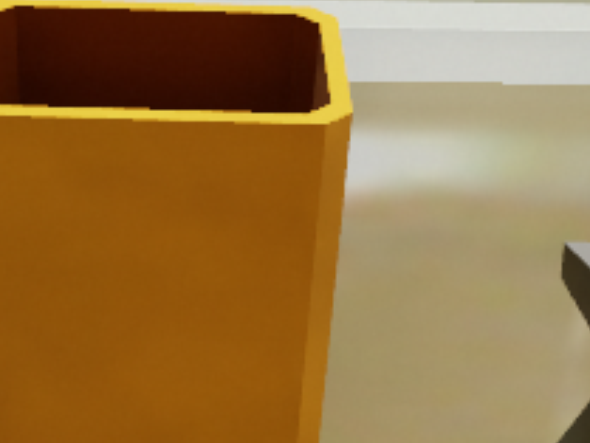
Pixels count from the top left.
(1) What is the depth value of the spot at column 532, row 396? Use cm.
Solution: Approximately 20.8 centimetres.
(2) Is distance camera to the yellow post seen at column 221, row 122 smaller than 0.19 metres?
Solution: Yes.
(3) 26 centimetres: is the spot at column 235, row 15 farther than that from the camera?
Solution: No.
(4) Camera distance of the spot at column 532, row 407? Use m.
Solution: About 0.210 metres from the camera.
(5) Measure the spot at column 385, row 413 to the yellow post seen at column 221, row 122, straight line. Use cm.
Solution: Close to 8.9 centimetres.
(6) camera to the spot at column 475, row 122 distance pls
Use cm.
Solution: I'd say 17.3 centimetres.
